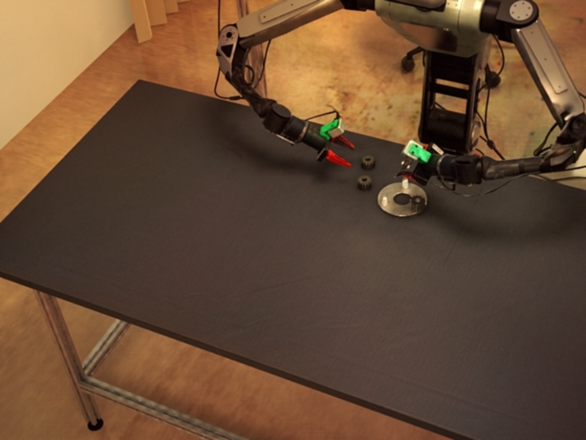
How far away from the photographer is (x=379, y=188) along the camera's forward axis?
2720mm

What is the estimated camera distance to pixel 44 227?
271.0 centimetres

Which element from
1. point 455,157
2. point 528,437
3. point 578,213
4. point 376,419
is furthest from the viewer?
point 376,419

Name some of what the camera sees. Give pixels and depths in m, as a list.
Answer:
- silver carrier disc (391, 207): 2.649 m

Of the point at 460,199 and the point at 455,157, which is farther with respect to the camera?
the point at 460,199

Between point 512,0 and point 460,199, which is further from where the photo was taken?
point 460,199

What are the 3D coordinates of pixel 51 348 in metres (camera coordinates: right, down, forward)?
(-0.903, 0.477, 3.552)

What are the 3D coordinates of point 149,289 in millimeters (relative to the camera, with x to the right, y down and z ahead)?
(-378, 183, 2508)

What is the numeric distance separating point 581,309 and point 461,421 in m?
0.46

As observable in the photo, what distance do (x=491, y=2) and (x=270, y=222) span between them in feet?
2.73

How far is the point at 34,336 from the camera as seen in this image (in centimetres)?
359.9

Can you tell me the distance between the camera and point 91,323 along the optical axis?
362.4cm

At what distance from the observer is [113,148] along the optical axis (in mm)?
2942

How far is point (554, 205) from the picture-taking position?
102.96 inches

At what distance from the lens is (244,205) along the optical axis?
271.1cm

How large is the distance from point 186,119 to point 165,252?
22.93 inches

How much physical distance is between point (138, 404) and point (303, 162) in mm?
933

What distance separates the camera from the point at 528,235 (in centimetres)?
254.1
